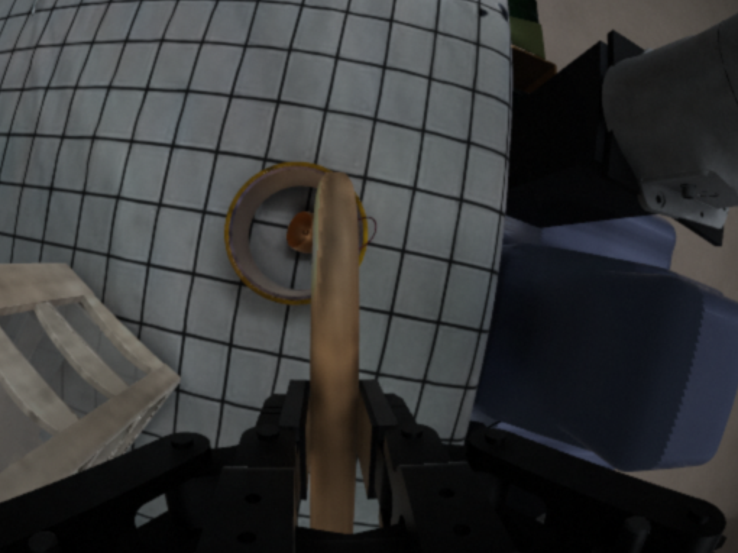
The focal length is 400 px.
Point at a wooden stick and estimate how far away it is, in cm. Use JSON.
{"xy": [326, 448], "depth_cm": 11.3}
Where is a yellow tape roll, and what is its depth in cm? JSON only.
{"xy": [238, 243], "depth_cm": 25.3}
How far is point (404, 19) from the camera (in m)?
0.279
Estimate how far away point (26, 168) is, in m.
0.290
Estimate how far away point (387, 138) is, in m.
0.287
